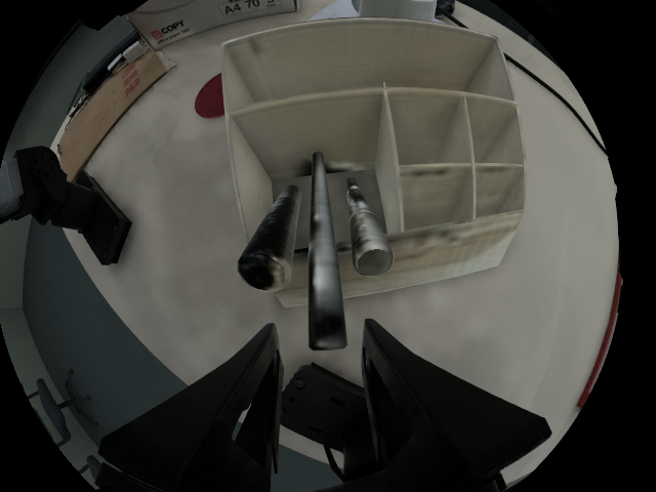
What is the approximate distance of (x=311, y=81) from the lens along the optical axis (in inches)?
6.52

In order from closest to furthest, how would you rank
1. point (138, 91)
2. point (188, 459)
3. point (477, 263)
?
point (188, 459), point (477, 263), point (138, 91)

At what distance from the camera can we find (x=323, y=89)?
178 millimetres

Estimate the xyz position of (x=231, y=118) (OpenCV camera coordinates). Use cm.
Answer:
(-6.4, -8.4, 12.8)

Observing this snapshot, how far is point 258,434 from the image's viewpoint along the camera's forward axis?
63mm

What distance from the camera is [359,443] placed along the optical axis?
13.3cm

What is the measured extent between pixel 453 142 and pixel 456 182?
0.034m

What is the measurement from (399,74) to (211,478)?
0.847ft

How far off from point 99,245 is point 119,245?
0.031 meters

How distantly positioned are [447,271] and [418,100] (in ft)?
0.474

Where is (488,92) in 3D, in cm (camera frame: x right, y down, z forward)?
(14.8, -14.1, 14.4)

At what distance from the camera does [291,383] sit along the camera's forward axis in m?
0.173

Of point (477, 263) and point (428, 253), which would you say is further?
point (477, 263)

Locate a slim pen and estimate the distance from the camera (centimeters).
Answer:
[329,329], 10.6 centimeters

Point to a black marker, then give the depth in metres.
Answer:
(259, 273), 0.112 metres

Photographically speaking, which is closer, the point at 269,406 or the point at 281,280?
the point at 269,406

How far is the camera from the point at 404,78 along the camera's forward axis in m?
0.168

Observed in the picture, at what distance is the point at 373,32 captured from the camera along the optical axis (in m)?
0.116

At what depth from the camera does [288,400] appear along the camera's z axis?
0.171 meters

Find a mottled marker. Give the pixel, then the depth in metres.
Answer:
(363, 232), 0.120 metres
